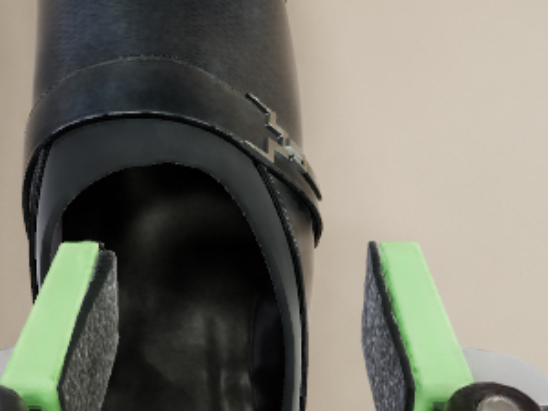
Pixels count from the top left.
What left-right and up-down translation of the end effector aligns it with point (474, 10), leaving depth alone (cm)? Answer: right 9.3; up 0.9
Estimate how far point (17, 315) sits to the left or right of the gripper tips. Report lengths in cm. Answer: left 8.3
Need the vertical delta between the gripper's pointing axis and point (17, 315) in tool coordinates. Report lengths in cm. Answer: down 8.2
How far past the fingertips, in the pointing direction, is point (474, 10) (cm)? Answer: 18.3
